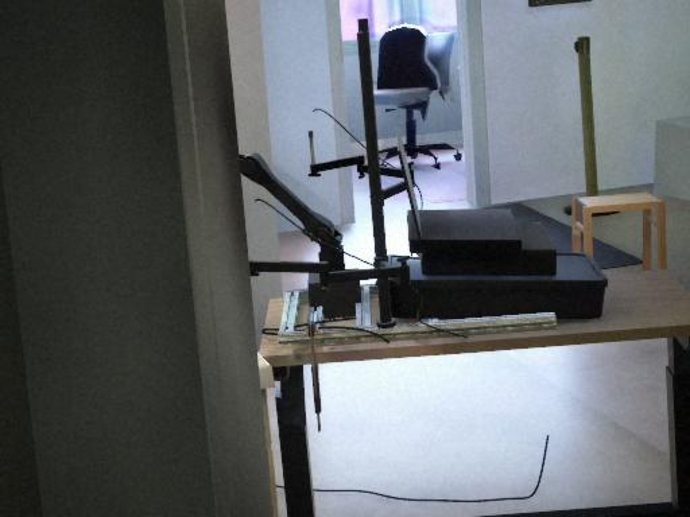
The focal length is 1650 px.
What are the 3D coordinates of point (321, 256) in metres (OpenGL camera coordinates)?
(-0.064, 0.005, -4.437)

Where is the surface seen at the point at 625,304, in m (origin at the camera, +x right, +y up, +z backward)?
(0.736, -0.122, -4.310)

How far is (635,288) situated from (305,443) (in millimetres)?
988

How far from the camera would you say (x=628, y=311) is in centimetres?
424.1

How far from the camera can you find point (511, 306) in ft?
13.688

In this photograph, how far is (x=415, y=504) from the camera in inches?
207.16

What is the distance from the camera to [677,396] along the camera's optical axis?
4.370 m

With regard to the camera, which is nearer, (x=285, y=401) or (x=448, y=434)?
(x=285, y=401)

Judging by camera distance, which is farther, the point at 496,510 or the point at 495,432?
the point at 495,432

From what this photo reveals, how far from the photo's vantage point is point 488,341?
13.407 ft

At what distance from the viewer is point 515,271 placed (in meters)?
4.183

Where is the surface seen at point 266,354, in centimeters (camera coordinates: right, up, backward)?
(-19.7, -24.1, -411.8)

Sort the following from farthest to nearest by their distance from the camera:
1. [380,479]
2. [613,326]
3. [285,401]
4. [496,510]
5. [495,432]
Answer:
[495,432] → [380,479] → [496,510] → [285,401] → [613,326]

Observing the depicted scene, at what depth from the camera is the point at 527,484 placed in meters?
5.365

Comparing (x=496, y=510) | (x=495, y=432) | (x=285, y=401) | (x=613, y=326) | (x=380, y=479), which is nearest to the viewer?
(x=613, y=326)

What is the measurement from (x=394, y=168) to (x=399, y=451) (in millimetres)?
1359

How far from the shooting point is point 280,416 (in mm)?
4404

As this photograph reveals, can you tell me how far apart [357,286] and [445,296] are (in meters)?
0.322

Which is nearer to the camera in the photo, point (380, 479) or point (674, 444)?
point (674, 444)

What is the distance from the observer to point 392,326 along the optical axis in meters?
4.134

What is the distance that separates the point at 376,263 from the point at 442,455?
5.697 ft

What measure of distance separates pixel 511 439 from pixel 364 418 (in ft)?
2.045

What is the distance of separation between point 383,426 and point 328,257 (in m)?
1.737
